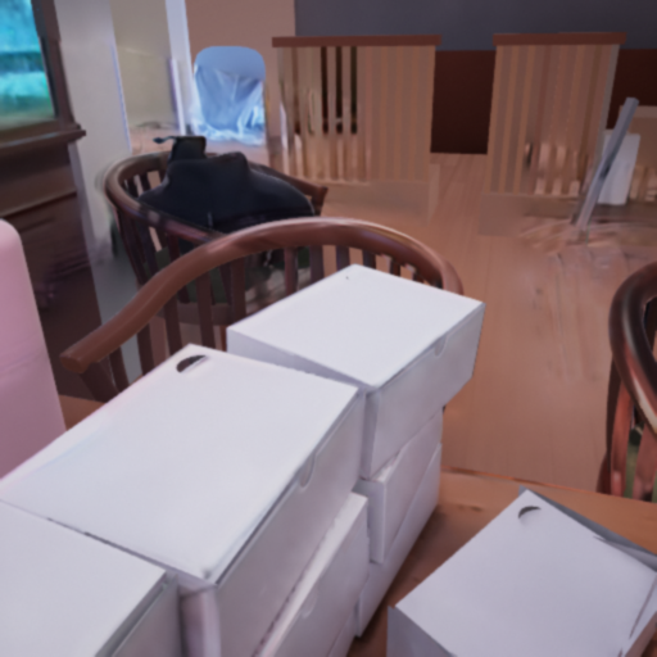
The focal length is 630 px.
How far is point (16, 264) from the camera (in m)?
0.525
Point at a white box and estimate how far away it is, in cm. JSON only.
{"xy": [225, 506], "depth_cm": 28.1}
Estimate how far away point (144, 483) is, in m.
0.292
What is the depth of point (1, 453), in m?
0.564
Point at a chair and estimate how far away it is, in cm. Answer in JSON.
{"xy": [318, 230], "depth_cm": 128.7}
